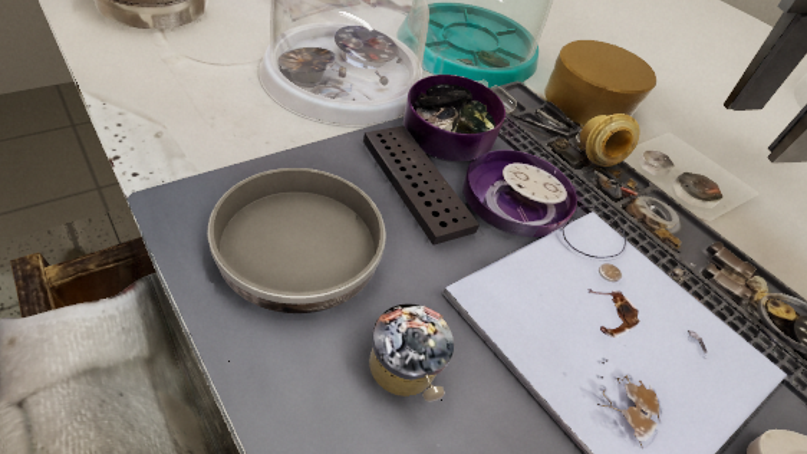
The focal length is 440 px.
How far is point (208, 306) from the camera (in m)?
0.162
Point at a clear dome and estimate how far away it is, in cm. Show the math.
Location: (376, 28)
Edge pixels: (269, 20), (429, 20)
Size in pixels = 429 - 269 = 160 px
Actual size ≈ 8.2 cm
Distance = focal length · actual size / size in pixels = 440 · 8.2 / 160 = 22.5 cm
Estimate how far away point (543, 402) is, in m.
0.154
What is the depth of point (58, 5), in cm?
27.1
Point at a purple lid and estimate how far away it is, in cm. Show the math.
Location: (487, 175)
Edge pixels: (468, 168), (569, 218)
Size in pixels = √((569 - 468)² + (218 - 168)²) = 113 px
Actual size ≈ 5.5 cm
Distance = focal length · actual size / size in pixels = 440 · 5.5 / 113 = 21.4 cm
